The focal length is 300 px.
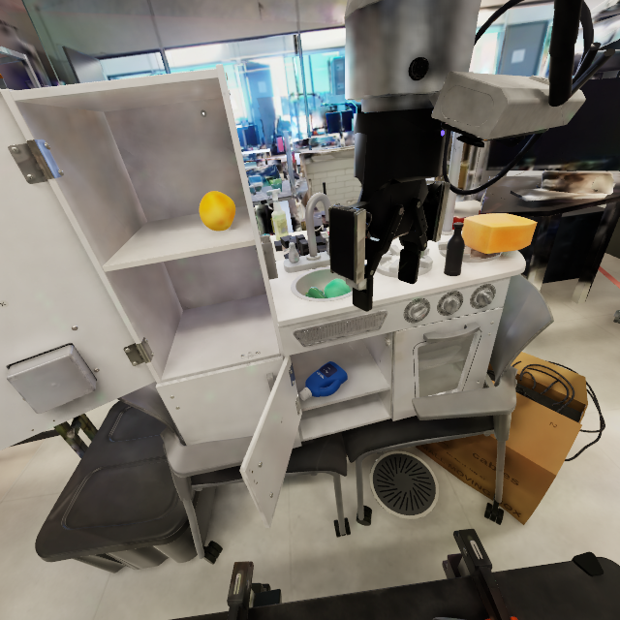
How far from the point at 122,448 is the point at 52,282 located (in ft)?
2.840

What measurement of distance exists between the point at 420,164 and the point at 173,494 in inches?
42.85

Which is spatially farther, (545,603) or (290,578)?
(290,578)

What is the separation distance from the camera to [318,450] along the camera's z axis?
0.795m

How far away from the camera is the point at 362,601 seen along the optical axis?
1.089 ft

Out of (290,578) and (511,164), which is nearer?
(511,164)

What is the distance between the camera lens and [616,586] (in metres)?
0.321

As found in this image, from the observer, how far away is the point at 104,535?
0.844m

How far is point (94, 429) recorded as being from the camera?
1.295 metres

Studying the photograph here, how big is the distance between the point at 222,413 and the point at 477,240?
2.199 ft

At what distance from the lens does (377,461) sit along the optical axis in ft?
3.975

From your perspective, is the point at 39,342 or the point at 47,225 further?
the point at 39,342

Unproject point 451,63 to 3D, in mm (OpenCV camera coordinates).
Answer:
(90, -156, 191)

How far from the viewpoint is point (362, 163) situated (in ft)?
0.789

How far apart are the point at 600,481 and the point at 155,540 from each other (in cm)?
146.4

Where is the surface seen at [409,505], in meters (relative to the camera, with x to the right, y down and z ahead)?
(0.352, 0.692, 1.067)

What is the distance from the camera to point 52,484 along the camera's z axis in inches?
51.00

